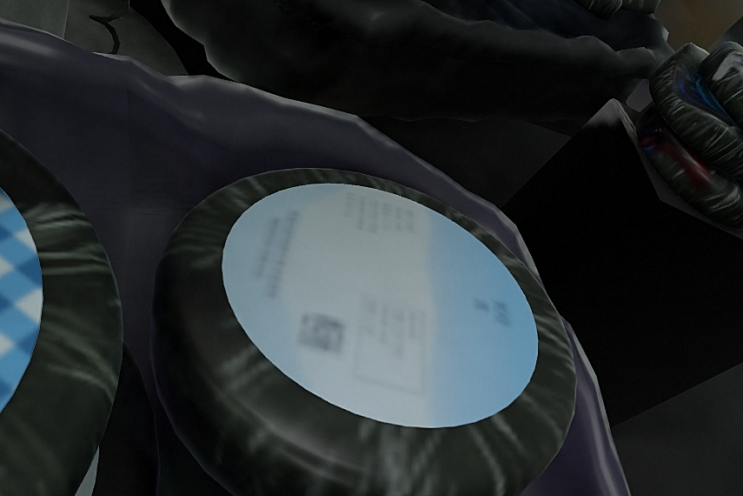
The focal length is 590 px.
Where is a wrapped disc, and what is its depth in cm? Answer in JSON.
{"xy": [426, 351], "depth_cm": 24.2}
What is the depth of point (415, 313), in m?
0.26
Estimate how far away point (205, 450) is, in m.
0.21
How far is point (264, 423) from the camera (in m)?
0.20
